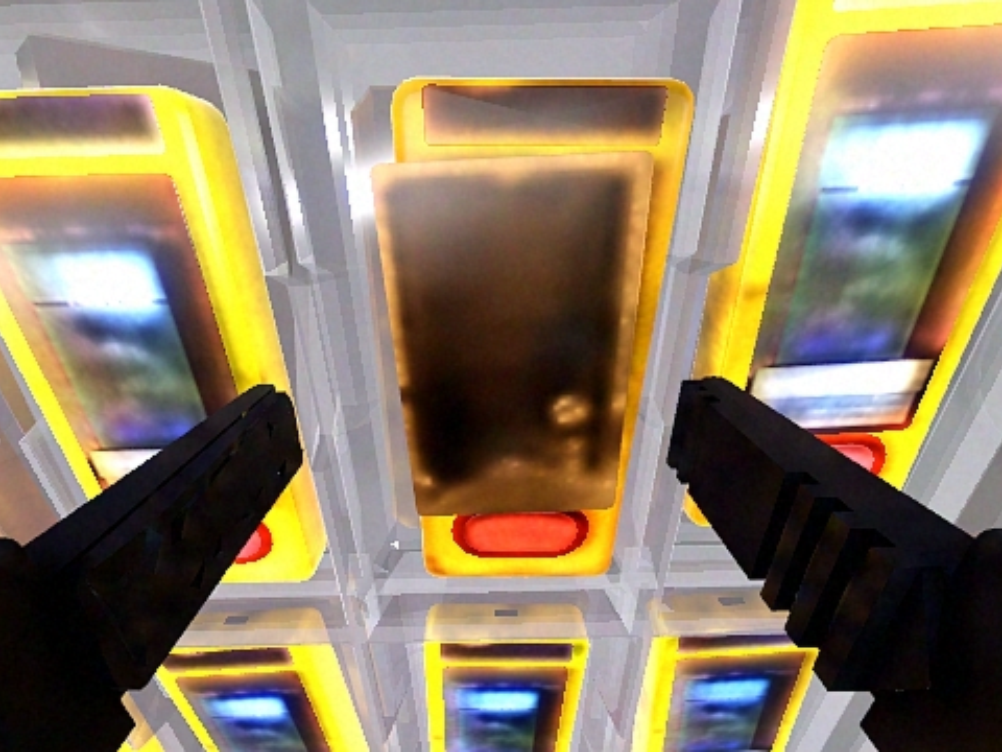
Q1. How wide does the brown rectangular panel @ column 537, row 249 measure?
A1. 5.5 cm.

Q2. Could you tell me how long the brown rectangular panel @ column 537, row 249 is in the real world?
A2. 8.6 cm.

